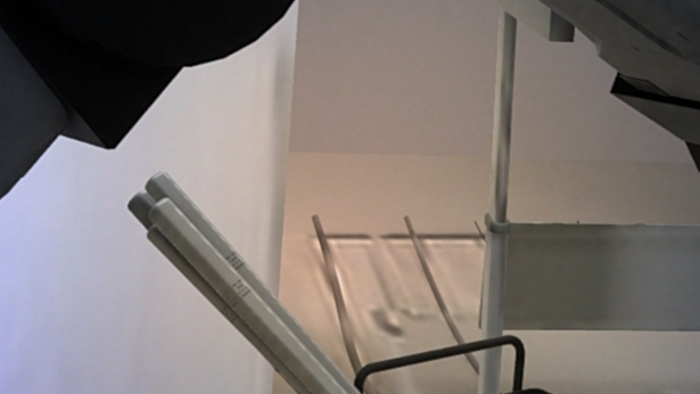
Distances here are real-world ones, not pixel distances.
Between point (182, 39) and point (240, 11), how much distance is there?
0.040 feet

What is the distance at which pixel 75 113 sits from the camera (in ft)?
0.927

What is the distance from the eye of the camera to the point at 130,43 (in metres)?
0.272

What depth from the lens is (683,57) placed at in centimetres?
41.9

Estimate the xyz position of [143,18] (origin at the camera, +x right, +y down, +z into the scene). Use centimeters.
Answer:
(-3.2, -2.7, 27.2)

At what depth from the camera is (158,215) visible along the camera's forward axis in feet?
1.620

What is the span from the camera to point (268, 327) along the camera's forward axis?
491mm

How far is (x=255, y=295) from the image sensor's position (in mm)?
493

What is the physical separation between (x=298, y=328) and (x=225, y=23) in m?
0.229

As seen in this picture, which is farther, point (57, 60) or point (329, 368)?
point (329, 368)

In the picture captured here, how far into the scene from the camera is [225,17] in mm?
283

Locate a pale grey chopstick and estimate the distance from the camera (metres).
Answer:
(301,360), 0.490 metres

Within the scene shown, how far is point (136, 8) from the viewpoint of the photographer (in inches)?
10.67

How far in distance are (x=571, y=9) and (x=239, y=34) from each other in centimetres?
14.7

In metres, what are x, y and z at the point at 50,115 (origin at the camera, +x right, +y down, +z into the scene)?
(-0.048, -0.013, 0.283)

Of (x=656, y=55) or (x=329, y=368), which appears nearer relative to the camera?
(x=656, y=55)

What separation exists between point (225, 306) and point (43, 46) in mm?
231
